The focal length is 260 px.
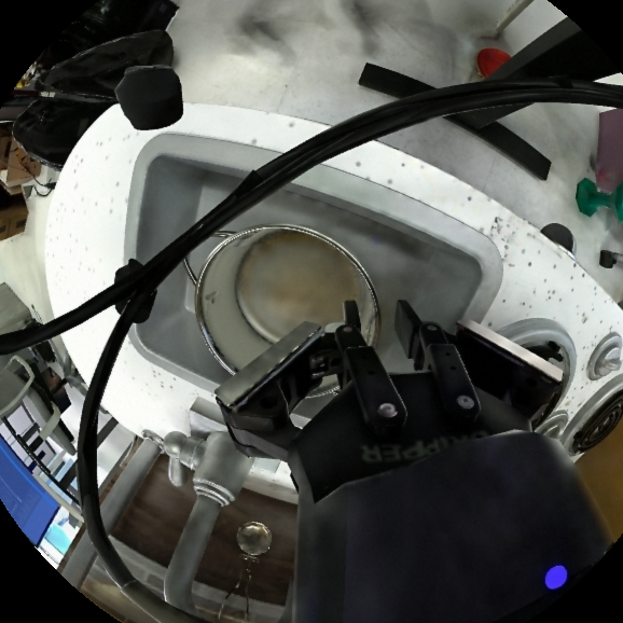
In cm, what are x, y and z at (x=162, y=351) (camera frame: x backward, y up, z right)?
(-20.0, -3.6, -13.0)

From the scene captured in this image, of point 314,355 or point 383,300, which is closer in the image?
point 314,355

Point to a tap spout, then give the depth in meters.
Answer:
(195, 524), 0.127 meters

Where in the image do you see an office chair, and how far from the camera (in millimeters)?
(609, 255), 454 millimeters

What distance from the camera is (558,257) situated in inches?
4.42

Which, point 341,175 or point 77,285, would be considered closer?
point 341,175

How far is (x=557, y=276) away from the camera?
0.12 meters

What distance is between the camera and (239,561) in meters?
0.19

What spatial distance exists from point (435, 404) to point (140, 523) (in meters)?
0.34

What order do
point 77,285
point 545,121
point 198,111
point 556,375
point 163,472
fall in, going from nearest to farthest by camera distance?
1. point 556,375
2. point 198,111
3. point 77,285
4. point 163,472
5. point 545,121

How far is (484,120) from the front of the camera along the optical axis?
39.2cm

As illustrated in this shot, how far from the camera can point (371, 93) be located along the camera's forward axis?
0.50 metres

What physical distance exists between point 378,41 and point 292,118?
728 mm

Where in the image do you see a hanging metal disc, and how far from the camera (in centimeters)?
[254, 542], 18.8 centimeters

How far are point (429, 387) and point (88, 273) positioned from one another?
0.899 feet

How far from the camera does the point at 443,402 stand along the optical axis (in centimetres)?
7.3

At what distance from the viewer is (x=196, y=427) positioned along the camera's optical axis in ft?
0.67

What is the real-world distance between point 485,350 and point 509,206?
0.74 m

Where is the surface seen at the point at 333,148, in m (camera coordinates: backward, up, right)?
(-0.054, 0.039, 0.005)

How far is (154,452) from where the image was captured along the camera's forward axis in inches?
9.96

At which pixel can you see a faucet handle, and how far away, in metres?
[175, 450], 0.175 metres
